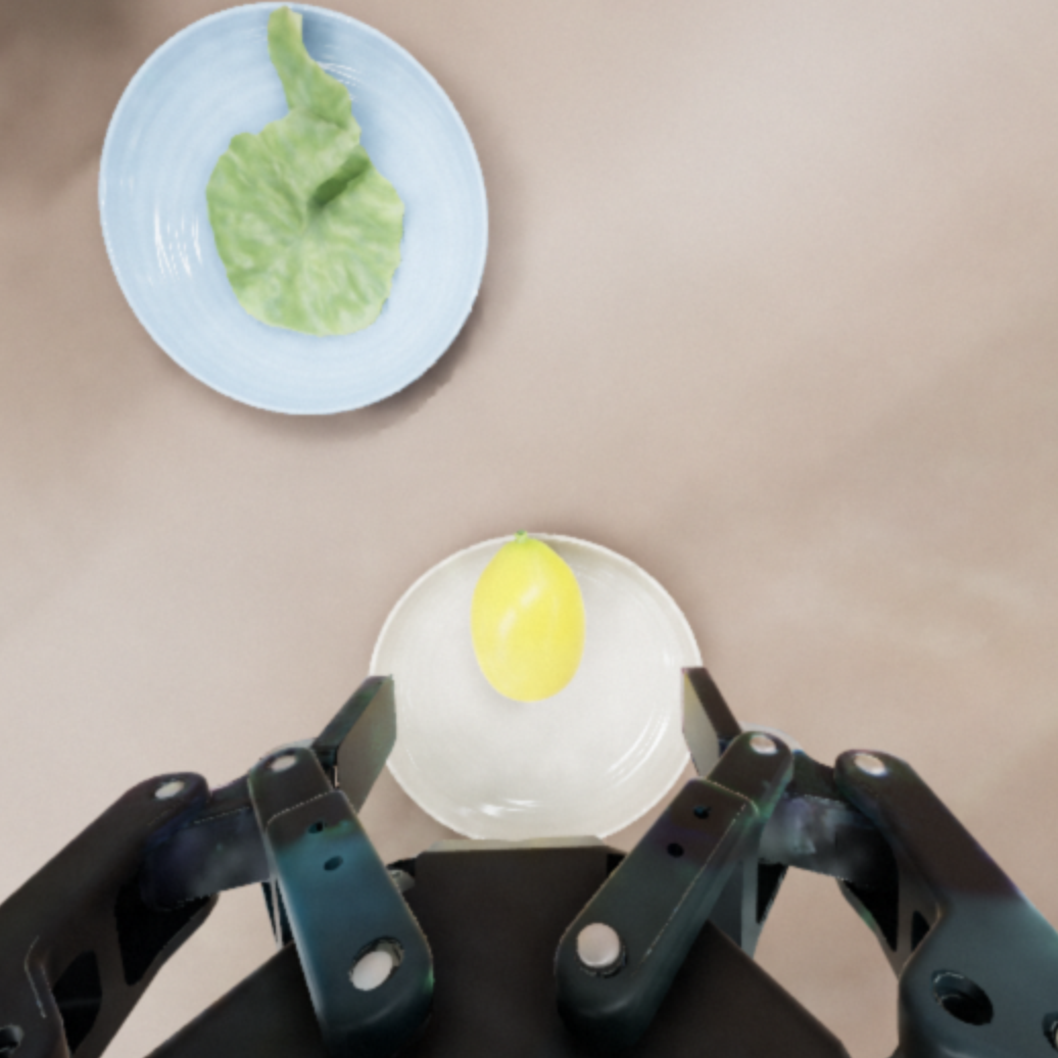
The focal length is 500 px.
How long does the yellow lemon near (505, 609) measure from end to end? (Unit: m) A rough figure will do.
Somewhere around 0.09 m.
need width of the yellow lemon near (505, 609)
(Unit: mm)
Maybe 61 mm.
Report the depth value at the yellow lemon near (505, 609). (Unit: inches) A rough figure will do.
Maybe 10 in.
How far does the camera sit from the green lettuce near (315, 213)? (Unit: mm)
The camera is 276 mm from the green lettuce near (315, 213).
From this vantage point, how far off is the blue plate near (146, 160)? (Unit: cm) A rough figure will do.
Estimated at 26 cm.
